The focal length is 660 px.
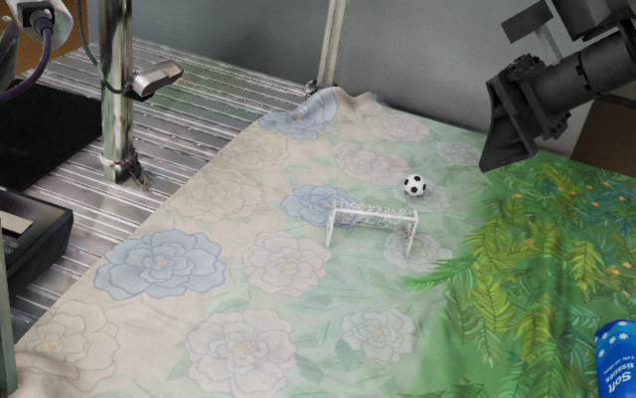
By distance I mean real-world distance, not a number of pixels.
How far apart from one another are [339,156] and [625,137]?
774mm

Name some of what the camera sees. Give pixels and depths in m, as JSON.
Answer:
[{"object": "soccer ball", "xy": [413, 182], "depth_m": 0.999}, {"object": "white goal", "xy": [414, 213], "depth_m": 0.865}]

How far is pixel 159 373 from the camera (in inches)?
26.08

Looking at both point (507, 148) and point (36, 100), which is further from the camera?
point (36, 100)

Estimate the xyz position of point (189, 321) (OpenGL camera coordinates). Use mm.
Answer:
(-142, -136, -727)

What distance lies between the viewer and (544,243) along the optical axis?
0.942 metres

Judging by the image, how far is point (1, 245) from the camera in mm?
499

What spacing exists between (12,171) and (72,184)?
0.079 m

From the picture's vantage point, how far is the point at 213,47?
1395 millimetres

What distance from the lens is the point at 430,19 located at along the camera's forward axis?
1.212 m

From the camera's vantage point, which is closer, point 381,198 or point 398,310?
point 398,310

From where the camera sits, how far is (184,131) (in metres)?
1.095

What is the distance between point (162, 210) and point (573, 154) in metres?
0.894

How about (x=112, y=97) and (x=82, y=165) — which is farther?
(x=82, y=165)

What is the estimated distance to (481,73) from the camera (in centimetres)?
122.7

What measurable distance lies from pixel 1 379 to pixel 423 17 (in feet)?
3.076

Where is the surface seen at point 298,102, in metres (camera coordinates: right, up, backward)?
(-0.037, 0.183, -1.255)

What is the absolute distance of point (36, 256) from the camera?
2.377 feet
